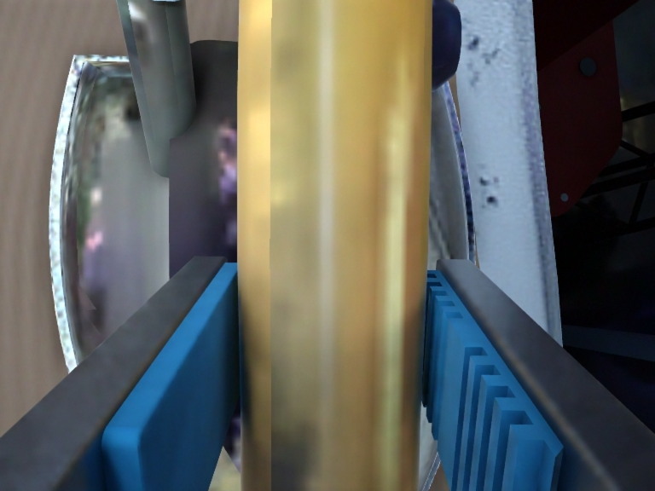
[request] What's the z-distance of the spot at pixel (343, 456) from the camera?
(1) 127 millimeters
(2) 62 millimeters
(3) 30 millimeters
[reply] 2
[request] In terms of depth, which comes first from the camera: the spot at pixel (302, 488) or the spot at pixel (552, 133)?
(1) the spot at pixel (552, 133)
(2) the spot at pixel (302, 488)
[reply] 2
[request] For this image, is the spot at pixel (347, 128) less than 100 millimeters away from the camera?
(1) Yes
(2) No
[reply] 1
